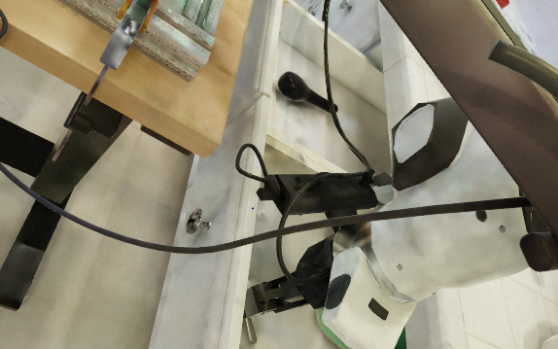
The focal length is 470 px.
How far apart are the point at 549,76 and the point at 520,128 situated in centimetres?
3.4

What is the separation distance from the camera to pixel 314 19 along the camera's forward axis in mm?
861

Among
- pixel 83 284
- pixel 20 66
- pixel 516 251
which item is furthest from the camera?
pixel 20 66

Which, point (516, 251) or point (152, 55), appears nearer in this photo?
point (516, 251)

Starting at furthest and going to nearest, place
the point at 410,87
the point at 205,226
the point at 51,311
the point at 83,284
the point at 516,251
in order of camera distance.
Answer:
1. the point at 83,284
2. the point at 51,311
3. the point at 410,87
4. the point at 205,226
5. the point at 516,251

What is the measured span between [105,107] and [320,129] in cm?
48.2

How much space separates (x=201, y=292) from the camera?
47.4 centimetres

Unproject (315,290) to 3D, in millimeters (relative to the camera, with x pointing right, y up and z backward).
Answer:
(35, -112, -455)

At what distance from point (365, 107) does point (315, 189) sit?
1.920ft

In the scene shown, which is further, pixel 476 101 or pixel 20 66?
pixel 20 66

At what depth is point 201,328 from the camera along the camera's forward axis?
1.450 ft

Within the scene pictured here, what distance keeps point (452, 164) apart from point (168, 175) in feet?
4.042

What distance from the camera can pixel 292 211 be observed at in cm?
42.4

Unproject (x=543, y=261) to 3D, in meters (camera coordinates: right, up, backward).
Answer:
(0.091, -0.030, -0.166)

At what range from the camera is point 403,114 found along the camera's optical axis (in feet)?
2.359

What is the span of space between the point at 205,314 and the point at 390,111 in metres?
0.455

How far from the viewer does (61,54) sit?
1.275ft

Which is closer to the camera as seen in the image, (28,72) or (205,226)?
(205,226)

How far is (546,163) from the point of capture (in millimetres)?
160

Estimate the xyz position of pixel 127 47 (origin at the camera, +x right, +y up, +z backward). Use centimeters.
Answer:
(-11.3, 9.5, -34.5)

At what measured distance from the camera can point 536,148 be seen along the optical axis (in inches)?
6.28

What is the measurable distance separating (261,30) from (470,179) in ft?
1.425

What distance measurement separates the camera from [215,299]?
1.459 ft
